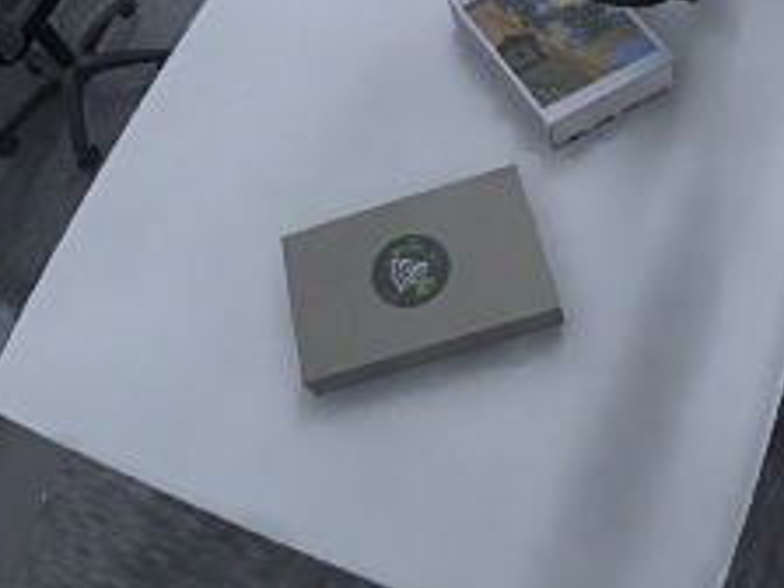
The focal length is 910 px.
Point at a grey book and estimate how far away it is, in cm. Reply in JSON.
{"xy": [344, 278], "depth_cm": 84.7}
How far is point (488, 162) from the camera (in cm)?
90.5
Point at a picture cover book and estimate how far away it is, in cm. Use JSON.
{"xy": [589, 61], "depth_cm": 87.2}
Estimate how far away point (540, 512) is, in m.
0.760
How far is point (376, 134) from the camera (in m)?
0.949
